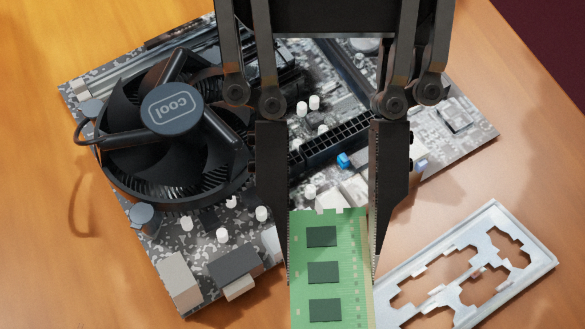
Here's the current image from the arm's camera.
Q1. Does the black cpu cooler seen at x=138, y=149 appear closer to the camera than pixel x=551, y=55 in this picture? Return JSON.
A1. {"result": true}

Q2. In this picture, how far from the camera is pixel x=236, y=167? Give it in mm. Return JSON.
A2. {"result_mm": 361}

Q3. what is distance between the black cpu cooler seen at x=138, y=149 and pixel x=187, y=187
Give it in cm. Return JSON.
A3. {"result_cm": 3.4}

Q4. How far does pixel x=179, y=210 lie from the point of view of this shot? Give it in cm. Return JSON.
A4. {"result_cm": 36.5}

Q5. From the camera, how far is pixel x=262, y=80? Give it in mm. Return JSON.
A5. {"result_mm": 225}

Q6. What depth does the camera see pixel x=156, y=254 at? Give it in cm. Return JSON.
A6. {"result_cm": 38.0}

